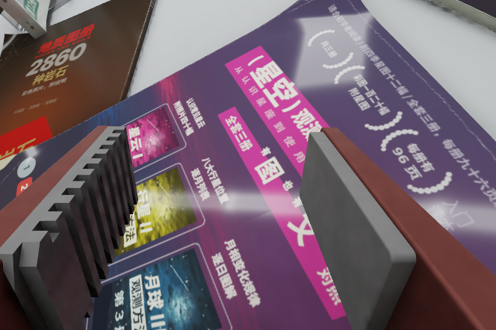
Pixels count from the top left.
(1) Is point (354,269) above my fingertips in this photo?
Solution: no
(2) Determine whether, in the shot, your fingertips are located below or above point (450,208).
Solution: above
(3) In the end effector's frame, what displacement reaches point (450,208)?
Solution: right: 3.2 inches, down: 1.1 inches, forward: 0.8 inches
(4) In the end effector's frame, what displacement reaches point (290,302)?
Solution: right: 1.0 inches, down: 2.4 inches, forward: 0.3 inches
